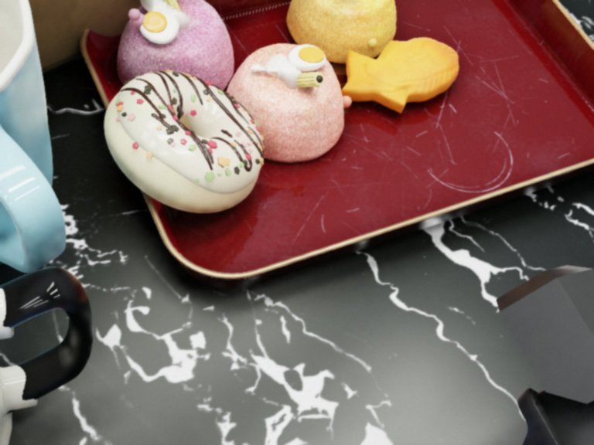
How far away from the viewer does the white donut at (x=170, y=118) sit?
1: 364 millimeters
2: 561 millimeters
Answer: 1: 364 millimeters
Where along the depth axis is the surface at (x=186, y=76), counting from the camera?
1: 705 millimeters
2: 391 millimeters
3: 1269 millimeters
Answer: 2: 391 millimeters
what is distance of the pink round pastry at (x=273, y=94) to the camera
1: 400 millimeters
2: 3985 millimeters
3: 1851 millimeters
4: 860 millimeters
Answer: 1: 400 millimeters
